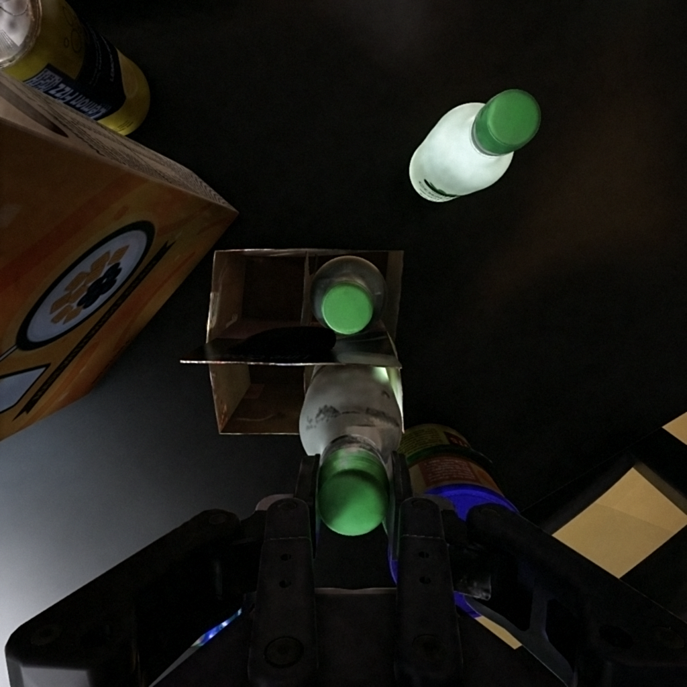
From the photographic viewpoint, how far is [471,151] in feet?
0.869

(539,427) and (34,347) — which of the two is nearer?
(34,347)

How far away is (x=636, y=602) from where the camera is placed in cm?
10.5

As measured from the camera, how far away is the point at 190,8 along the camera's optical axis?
1.203 feet

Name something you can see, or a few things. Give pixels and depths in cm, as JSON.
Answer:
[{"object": "white bottle", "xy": [449, 167], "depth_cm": 28.7}]

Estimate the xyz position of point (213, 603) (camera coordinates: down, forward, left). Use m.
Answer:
(0.071, 0.139, 0.035)

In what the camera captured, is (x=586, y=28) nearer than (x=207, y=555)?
No

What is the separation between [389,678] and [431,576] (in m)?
0.023

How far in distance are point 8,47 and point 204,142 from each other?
152 mm

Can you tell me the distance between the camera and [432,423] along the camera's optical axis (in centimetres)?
43.0

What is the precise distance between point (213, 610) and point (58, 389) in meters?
0.252

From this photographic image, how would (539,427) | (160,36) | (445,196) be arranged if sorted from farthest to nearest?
(539,427), (160,36), (445,196)

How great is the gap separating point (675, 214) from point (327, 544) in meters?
0.395

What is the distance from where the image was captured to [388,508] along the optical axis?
0.169m

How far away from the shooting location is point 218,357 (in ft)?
0.845

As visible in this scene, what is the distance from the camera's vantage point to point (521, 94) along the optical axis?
22.5 centimetres

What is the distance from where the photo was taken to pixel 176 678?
91 mm

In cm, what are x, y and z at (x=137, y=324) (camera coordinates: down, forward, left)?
(-1.4, 38.0, 15.4)
